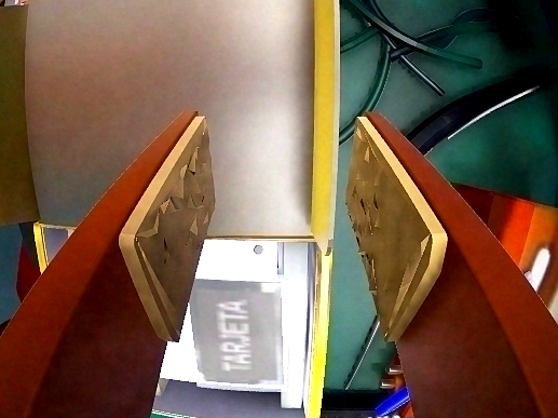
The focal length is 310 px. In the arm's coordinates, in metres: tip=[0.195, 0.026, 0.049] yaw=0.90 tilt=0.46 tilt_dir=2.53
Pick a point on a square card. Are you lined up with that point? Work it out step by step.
Square card: pixel (225, 304)
Going straight down, the gripper lands at: (283, 157)
Gap right in the image: about -0.039 m
Gap up in the image: about -0.099 m
Image right, in the arm's axes = (cos(yaw), sin(yaw)) = (cos(0.90), sin(0.90)) = (0.622, 0.783)
Image up, in the arm's axes = (-sin(yaw), cos(yaw)) = (-0.783, 0.622)
Move = gap right * image right + gap up * image up = -0.039 * (0.622, 0.783) + (-0.099) * (-0.783, 0.622) = (0.053, -0.092) m
Target = tip + move = (0.195, 0.026) + (0.053, -0.092) = (0.248, -0.066) m
Length of the move = sqrt(0.053^2 + (-0.092)^2) = 0.106 m
Lined up (within 0.02 m)? 0.106 >= 0.02, so no
